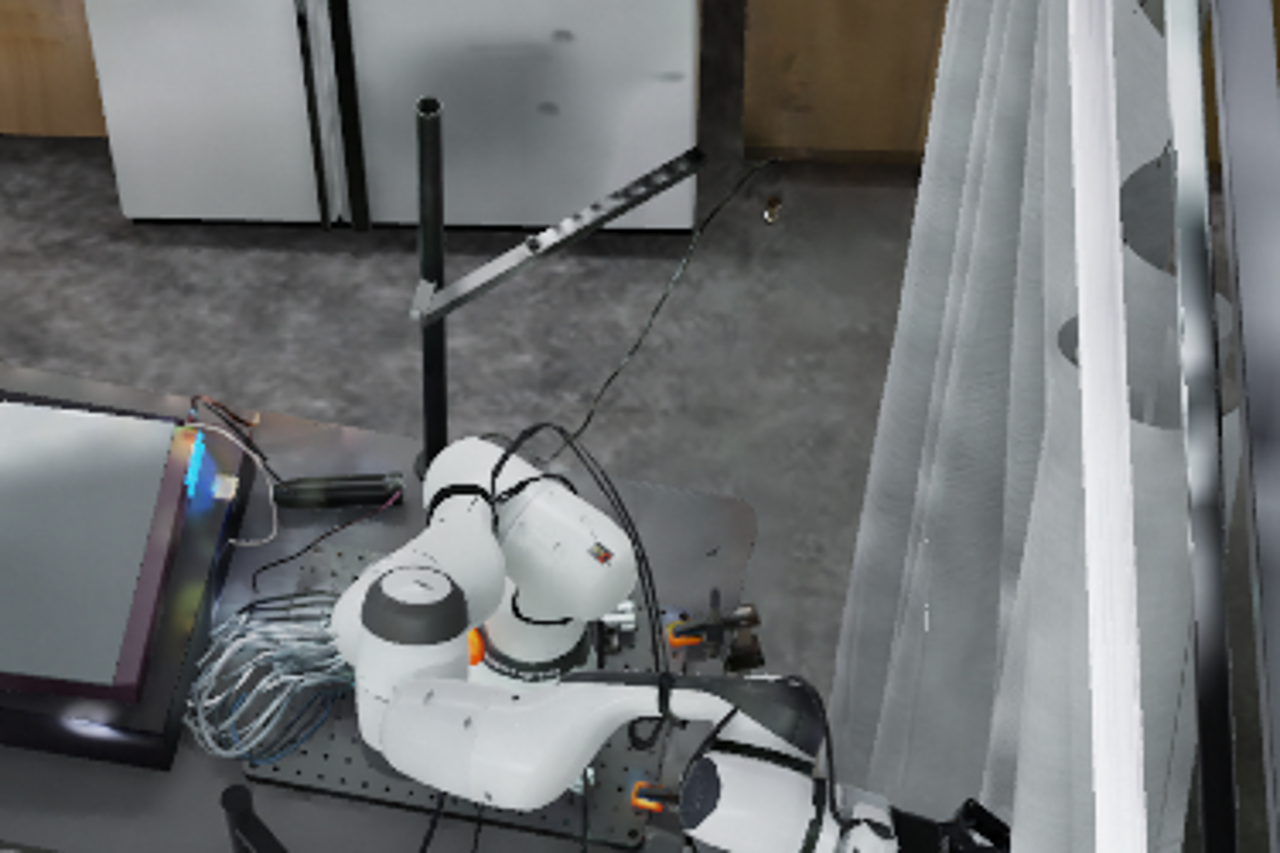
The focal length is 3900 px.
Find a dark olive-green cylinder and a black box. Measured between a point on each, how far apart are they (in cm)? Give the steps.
Dark olive-green cylinder: pixel (332, 493), depth ≈ 451.3 cm
Black box: pixel (148, 721), depth ≈ 426.6 cm
Offset across the image ≈ 28.6 cm
Depth offset = 451.3 - 426.6 = 24.7 cm
Distance = √(offset across the image² + depth offset²) = √(28.6² + 24.7²) = 37.8 cm
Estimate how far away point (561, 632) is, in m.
4.197
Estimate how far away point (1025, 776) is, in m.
3.417
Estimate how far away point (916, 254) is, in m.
4.362
